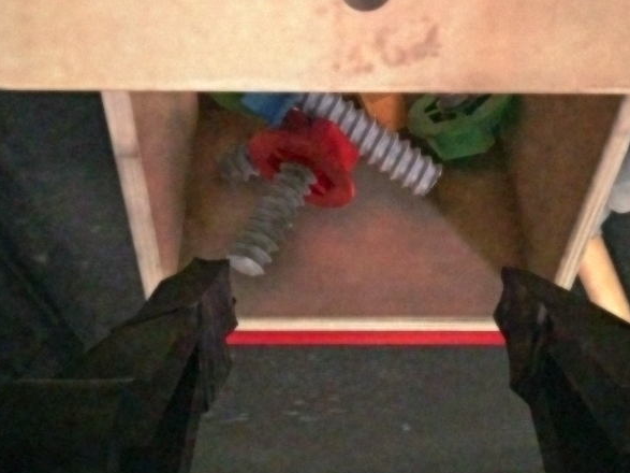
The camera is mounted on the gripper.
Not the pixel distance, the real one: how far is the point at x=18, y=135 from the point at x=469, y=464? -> Roughly 0.344 m.
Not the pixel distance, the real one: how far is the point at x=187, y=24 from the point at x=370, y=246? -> Roughly 0.117 m.
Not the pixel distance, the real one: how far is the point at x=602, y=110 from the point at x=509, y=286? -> Roughly 0.044 m.
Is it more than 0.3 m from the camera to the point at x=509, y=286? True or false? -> False.
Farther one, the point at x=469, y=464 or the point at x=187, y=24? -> The point at x=469, y=464.
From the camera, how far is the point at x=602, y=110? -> Roughly 0.184 m.
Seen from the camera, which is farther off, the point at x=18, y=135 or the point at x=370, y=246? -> The point at x=18, y=135.
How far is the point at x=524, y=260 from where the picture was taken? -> Roughly 0.244 m.
